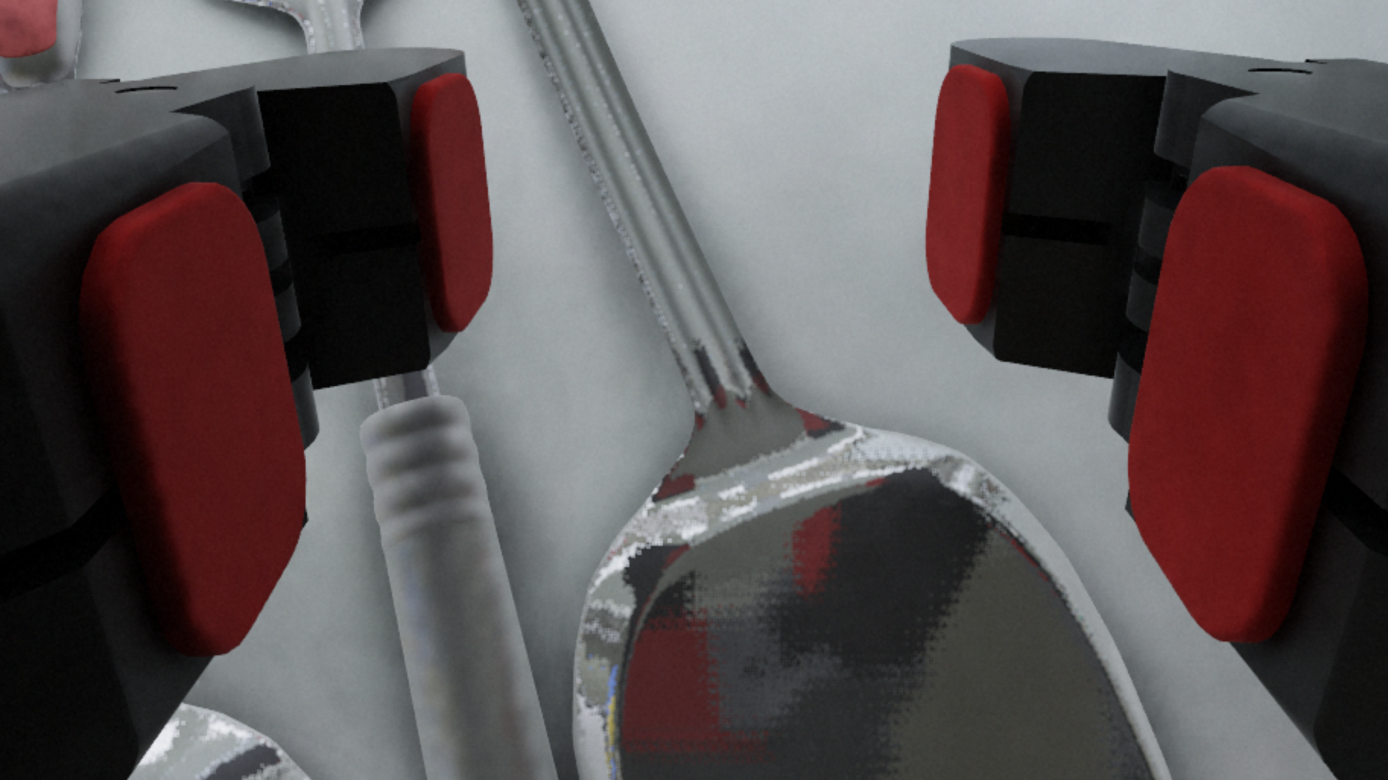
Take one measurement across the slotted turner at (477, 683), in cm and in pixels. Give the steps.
Actual span: about 1.9 cm
Endpoints: (412, 700), (530, 671)
Apparent span = sqrt((530 - 412)^2 + (700 - 671)^2) = 122 px
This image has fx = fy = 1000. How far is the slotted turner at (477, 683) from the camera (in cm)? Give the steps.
Distance from the camera = focal length * actual span / apparent span = 1000 * 1.9 / 122 = 15.6 cm
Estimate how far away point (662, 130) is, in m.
0.223
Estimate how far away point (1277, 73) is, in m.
0.104
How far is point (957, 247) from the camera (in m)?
0.143
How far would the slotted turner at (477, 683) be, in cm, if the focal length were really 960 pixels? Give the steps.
Distance from the camera = focal length * actual span / apparent span = 960 * 1.9 / 122 = 15.0 cm
